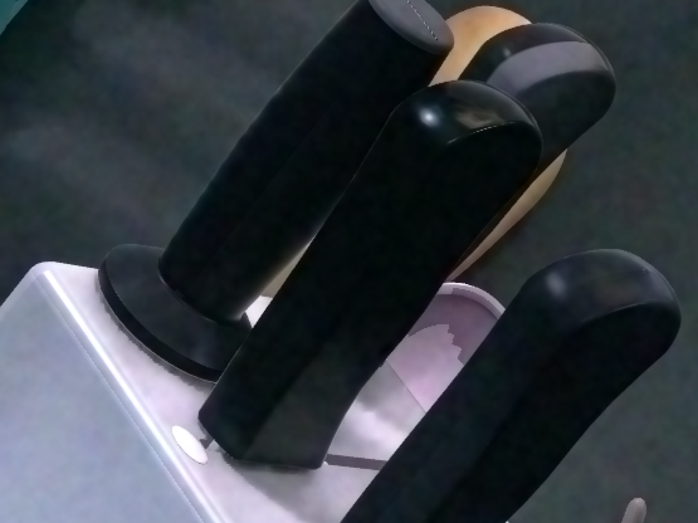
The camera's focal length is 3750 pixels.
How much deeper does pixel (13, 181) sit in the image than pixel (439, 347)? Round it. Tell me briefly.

The gap is 5 inches.

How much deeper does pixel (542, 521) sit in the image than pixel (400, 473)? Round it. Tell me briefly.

The gap is 8 inches.

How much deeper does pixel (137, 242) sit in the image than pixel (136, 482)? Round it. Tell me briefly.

The gap is 8 inches.

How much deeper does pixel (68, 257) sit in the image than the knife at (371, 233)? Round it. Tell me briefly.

The gap is 8 inches.

